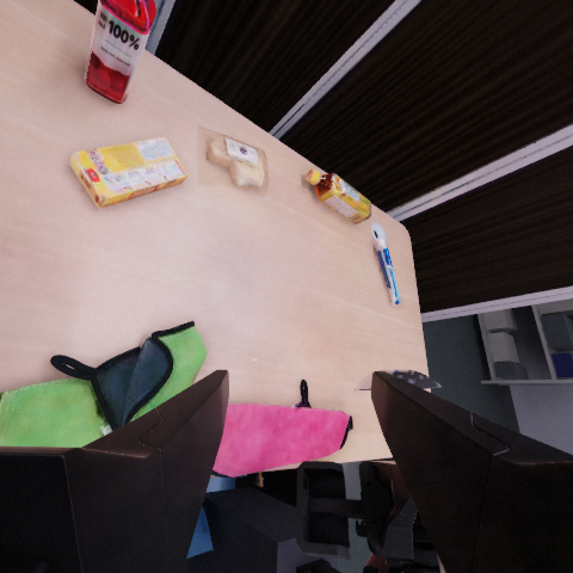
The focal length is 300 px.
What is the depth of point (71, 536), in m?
0.04
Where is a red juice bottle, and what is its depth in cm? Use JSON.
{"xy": [108, 59], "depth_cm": 41.6}
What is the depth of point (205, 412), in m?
0.08
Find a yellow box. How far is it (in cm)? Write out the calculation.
Pixel: (121, 173)
Edge pixels: (81, 182), (175, 153)
Size in pixels = sqrt((175 - 81)^2 + (182 - 153)^2) = 98 px
Real size: about 15.2 cm
Depth = focal length * real size / size in pixels = 300 * 15.2 / 98 = 46.5 cm
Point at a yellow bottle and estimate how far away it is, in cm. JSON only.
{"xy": [358, 211], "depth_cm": 77.7}
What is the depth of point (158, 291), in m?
0.45
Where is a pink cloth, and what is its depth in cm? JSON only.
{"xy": [273, 435], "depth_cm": 48.0}
